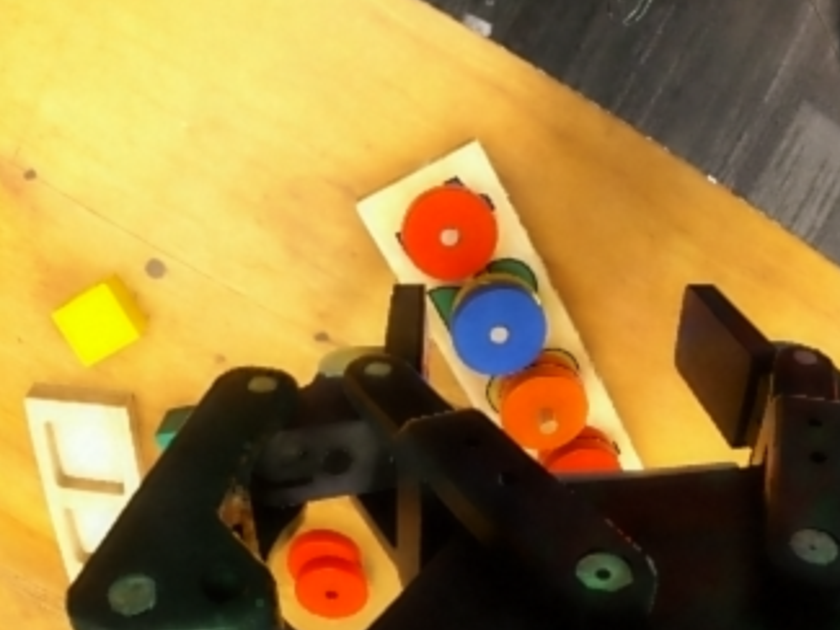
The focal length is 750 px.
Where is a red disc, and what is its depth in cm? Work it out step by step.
Position in the image: (427, 213)
Edge pixels: (415, 199), (483, 267)
Apparent size = √((483 − 415)² + (267 − 199)²) = 96 px
Real size ≈ 3.7 cm
Distance from the camera = focal length × real size ÷ apparent size = 750 × 3.7 ÷ 96 = 28.9 cm
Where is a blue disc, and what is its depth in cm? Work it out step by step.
Position in the image: (531, 324)
Edge pixels: (463, 363), (532, 294)
Apparent size = √((532 − 463)² + (363 − 294)²) = 98 px
Real size ≈ 3.8 cm
Distance from the camera = focal length × real size ÷ apparent size = 750 × 3.8 ÷ 98 = 29.1 cm
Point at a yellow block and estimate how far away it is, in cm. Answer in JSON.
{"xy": [112, 313], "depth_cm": 29.1}
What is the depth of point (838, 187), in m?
1.22
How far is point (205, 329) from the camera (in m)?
0.31
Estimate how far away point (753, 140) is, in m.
1.19
